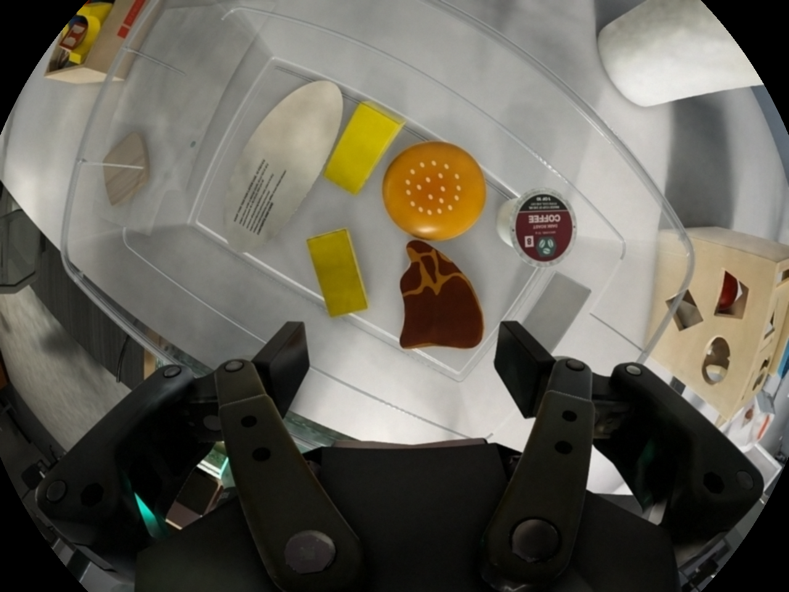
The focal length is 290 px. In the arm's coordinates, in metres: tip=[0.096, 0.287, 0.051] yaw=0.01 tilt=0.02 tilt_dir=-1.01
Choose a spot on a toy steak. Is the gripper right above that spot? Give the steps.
Toy steak: pixel (431, 292)
Spot straight below the gripper: (398, 276)
Error right in the picture ≈ 0.024 m
Error up in the picture ≈ -0.009 m
Picture right, in the arm's axes = (cos(yaw), sin(yaw)) = (cos(0.01), sin(0.01)) = (1.000, 0.010)
Picture up, in the arm's axes = (-sin(yaw), cos(yaw)) = (-0.010, 1.000)
Move = error right * picture right + error up * picture up = 0.024 * (1.000, 0.010) + (-0.009) * (-0.010, 1.000) = (0.024, -0.009) m
New position = tip + move = (0.096, 0.287) + (0.024, -0.009) = (0.120, 0.278) m
Length of the move = sqrt(0.024^2 + (-0.009)^2) = 0.026 m
Lined up (within 0.02 m)? 0.026 >= 0.02, so no
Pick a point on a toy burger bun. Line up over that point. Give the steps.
Toy burger bun: pixel (440, 196)
Spot straight below the gripper: (398, 276)
Error right in the picture ≈ 0.028 m
Error up in the picture ≈ 0.058 m
Picture right, in the arm's axes = (cos(yaw), sin(yaw)) = (cos(0.01), sin(0.01)) = (1.000, 0.010)
Picture up, in the arm's axes = (-sin(yaw), cos(yaw)) = (-0.010, 1.000)
Move = error right * picture right + error up * picture up = 0.028 * (1.000, 0.010) + 0.058 * (-0.010, 1.000) = (0.027, 0.058) m
New position = tip + move = (0.096, 0.287) + (0.027, 0.058) = (0.123, 0.345) m
Length of the move = sqrt(0.027^2 + 0.058^2) = 0.064 m
Lined up to begin with (within 0.02 m)? 0.064 >= 0.02, so no
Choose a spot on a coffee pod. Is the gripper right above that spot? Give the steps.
Coffee pod: pixel (548, 216)
Spot straight below the gripper: (398, 276)
Error right in the picture ≈ 0.092 m
Error up in the picture ≈ 0.050 m
Picture right, in the arm's axes = (cos(yaw), sin(yaw)) = (cos(0.01), sin(0.01)) = (1.000, 0.010)
Picture up, in the arm's axes = (-sin(yaw), cos(yaw)) = (-0.010, 1.000)
Move = error right * picture right + error up * picture up = 0.092 * (1.000, 0.010) + 0.050 * (-0.010, 1.000) = (0.091, 0.051) m
New position = tip + move = (0.096, 0.287) + (0.091, 0.051) = (0.187, 0.338) m
Length of the move = sqrt(0.091^2 + 0.051^2) = 0.104 m
Lined up (within 0.02 m)? 0.104 >= 0.02, so no
